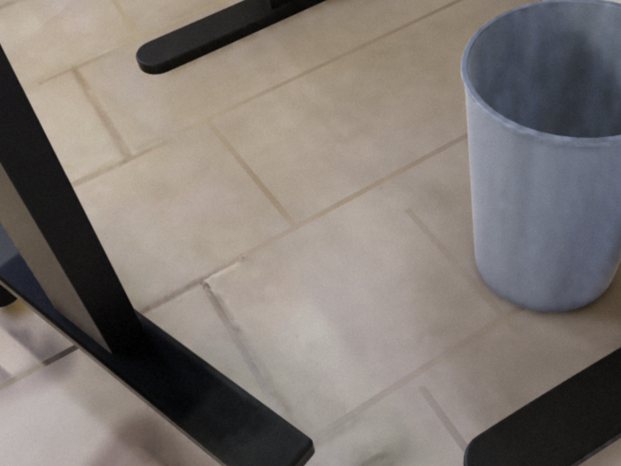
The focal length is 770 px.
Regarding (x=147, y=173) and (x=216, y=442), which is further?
(x=147, y=173)

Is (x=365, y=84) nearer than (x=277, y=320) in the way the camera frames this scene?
No

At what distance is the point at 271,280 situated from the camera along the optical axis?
1118 millimetres

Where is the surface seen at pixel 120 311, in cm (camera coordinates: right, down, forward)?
(-21.5, 8.9, 87.9)

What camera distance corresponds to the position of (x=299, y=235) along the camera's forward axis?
1167 mm

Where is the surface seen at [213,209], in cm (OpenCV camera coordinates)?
(-15.2, -3.6, 122.2)

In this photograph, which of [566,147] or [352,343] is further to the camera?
[352,343]

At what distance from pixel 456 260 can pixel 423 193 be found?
13.8cm

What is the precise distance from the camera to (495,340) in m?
1.011

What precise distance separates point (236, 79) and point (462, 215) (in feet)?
1.719

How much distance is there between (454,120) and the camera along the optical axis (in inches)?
50.80

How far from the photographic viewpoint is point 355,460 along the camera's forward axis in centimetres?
92.7

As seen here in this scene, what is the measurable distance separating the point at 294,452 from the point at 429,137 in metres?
0.641

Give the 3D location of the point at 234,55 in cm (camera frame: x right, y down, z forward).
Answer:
(-14.4, -33.8, 147.8)

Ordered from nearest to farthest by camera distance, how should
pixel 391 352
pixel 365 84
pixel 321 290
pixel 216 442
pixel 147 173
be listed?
pixel 216 442 < pixel 391 352 < pixel 321 290 < pixel 147 173 < pixel 365 84

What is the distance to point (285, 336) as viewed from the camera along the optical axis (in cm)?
105.3

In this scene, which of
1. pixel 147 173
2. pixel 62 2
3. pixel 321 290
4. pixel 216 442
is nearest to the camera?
pixel 216 442

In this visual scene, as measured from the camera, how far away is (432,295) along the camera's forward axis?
1068mm

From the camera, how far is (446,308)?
41.42 inches

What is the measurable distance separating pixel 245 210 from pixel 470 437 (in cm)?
49.5

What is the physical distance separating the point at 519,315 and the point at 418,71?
0.540 meters

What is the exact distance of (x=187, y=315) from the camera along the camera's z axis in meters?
1.096

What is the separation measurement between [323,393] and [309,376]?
31 mm
